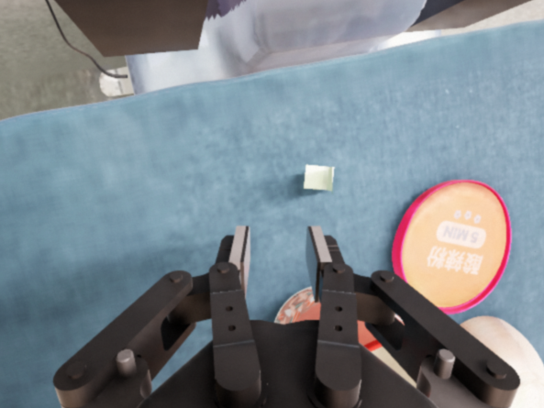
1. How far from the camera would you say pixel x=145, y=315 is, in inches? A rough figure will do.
5 in
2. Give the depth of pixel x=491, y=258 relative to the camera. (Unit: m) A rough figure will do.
0.33 m
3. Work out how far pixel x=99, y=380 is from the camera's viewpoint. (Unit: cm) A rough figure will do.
10 cm
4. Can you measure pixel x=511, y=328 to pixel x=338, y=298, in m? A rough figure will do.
0.32 m
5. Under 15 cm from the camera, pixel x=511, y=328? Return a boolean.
False
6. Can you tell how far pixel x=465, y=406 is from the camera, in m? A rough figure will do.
0.10 m
